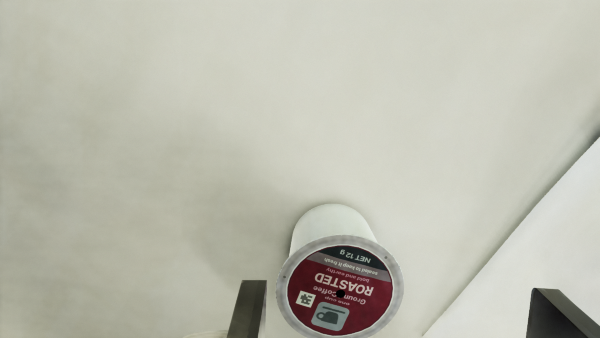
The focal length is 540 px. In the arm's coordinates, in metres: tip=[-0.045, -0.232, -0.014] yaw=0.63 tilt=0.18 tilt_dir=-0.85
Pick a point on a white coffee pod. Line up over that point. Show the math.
White coffee pod: at (353, 295)
Where the gripper would land: (356, 192)
Error right in the picture ≈ -0.005 m
Error up in the picture ≈ -0.025 m
Picture right, in the arm's axes = (cos(yaw), sin(yaw)) = (cos(0.63), sin(0.63)) = (0.808, 0.589)
Picture up, in the arm's axes = (-sin(yaw), cos(yaw)) = (-0.589, 0.808)
Move = error right · picture right + error up · picture up = -0.005 · (0.808, 0.589) + (-0.025) · (-0.589, 0.808) = (0.011, -0.023) m
Target = tip + move = (-0.045, -0.232) + (0.011, -0.023) = (-0.034, -0.255) m
Distance to move = √(0.011² + (-0.023)²) = 0.025 m
Lined up before the move (within 0.02 m)? 0.025 ≥ 0.02, so no
